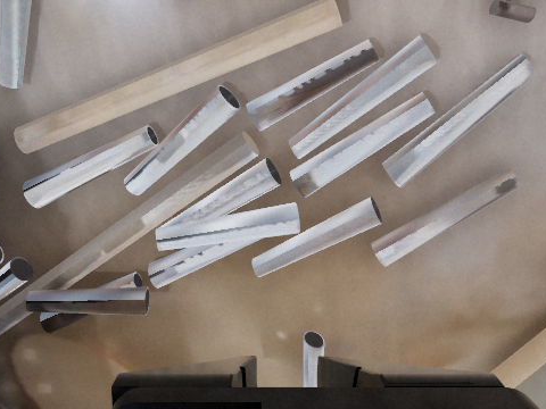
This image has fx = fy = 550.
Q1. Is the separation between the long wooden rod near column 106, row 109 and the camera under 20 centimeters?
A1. yes

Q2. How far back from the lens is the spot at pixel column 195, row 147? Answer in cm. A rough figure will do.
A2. 15

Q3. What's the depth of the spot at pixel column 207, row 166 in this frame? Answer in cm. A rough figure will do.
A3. 15

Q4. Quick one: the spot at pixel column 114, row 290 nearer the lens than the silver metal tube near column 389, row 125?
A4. no

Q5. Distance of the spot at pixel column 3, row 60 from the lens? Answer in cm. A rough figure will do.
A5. 14

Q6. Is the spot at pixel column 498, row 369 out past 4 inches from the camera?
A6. yes

